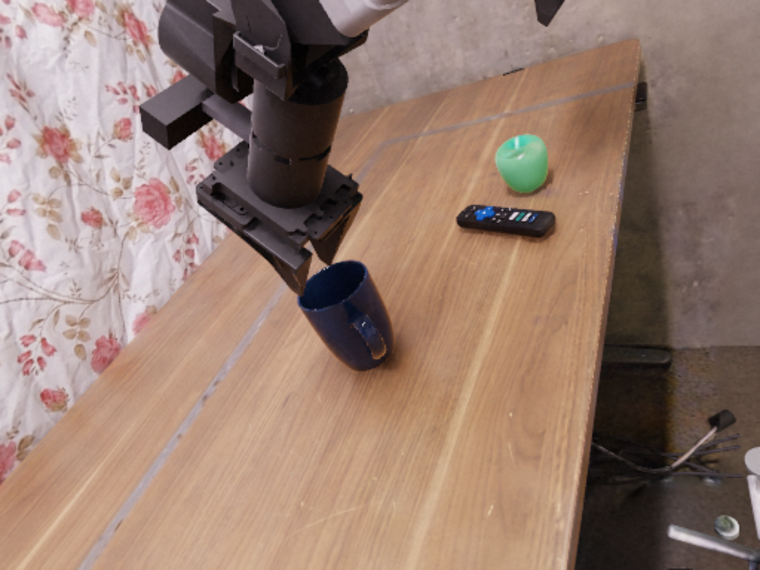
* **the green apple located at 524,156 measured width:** 0.069 m
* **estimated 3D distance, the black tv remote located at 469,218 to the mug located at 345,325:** 0.273 m
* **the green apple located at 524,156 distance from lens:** 0.720 m
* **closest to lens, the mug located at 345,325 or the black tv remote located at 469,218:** the mug
